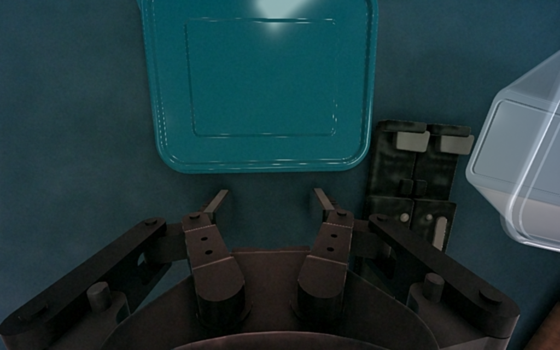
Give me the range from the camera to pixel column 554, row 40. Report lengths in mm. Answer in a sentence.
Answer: The estimated depth of pixel column 554, row 40 from the camera is 147 millimeters.
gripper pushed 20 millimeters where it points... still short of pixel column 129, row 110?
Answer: No
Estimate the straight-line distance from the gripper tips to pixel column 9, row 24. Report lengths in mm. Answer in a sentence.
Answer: Pixel column 9, row 24 lies roughly 189 millimeters from the fingertips.
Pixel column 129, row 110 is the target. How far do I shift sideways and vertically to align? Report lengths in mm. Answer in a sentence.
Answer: The horizontal and vertical correction to target pixel column 129, row 110 is 90 millimeters to the left and 63 millimeters up.
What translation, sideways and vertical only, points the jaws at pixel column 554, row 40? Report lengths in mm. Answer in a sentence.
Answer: To line the gripper up with pixel column 554, row 40, it should move 190 millimeters to the right and 107 millimeters up.
